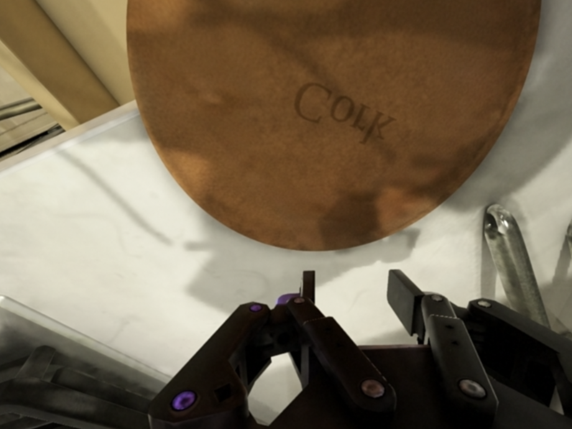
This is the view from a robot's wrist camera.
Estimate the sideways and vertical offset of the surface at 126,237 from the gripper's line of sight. left: 139 millimetres, up: 29 millimetres
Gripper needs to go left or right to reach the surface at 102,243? left
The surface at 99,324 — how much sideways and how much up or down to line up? left: 194 millimetres, down: 52 millimetres
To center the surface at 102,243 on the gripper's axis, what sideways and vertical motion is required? left: 154 millimetres, up: 25 millimetres
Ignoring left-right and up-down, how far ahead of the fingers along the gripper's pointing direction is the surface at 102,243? approx. 10 millimetres
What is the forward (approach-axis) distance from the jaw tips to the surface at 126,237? approx. 10 millimetres
